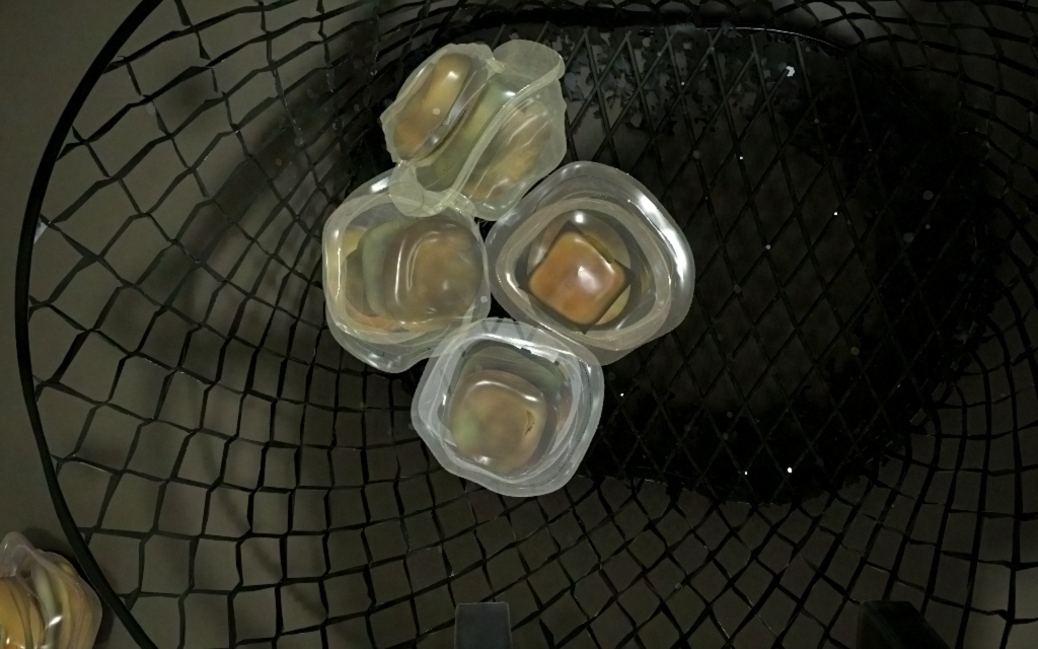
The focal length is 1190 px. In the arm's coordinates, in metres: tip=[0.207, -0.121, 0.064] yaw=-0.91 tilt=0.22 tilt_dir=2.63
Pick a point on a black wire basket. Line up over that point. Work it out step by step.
Black wire basket: at (937, 126)
Where the gripper would land: (699, 391)
Offset right in the picture ≈ 0.050 m
Offset up in the picture ≈ 0.065 m
Picture right, in the arm's axes = (cos(yaw), sin(yaw)) = (cos(-0.91), sin(-0.91)) = (0.614, -0.790)
Picture up, in the arm's axes = (-sin(yaw), cos(yaw)) = (0.790, 0.614)
Move = offset right × picture right + offset up × picture up = 0.050 × (0.614, -0.790) + 0.065 × (0.790, 0.614) = (0.082, 0.000) m
Goal = tip + move = (0.207, -0.121) + (0.082, 0.000) = (0.289, -0.121) m
Distance to move = √(0.082² + 0.000²) = 0.082 m
Already lined up (within 0.02 m)? 0.082 ≥ 0.02, so no
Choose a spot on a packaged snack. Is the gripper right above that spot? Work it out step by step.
Packaged snack: at (450, 109)
Where the gripper would land: (699, 391)
Offset right in the picture ≈ -0.054 m
Offset up in the picture ≈ 0.069 m
Picture right, in the arm's axes = (cos(yaw), sin(yaw)) = (cos(-0.91), sin(-0.91)) = (0.614, -0.790)
Picture up, in the arm's axes = (-sin(yaw), cos(yaw)) = (0.790, 0.614)
Move = offset right × picture right + offset up × picture up = -0.054 × (0.614, -0.790) + 0.069 × (0.790, 0.614) = (0.021, 0.085) m
Goal = tip + move = (0.207, -0.121) + (0.021, 0.085) = (0.228, -0.036) m
Distance to move = √(0.021² + 0.085²) = 0.088 m
Lined up (within 0.02 m)? 0.088 ≥ 0.02, so no
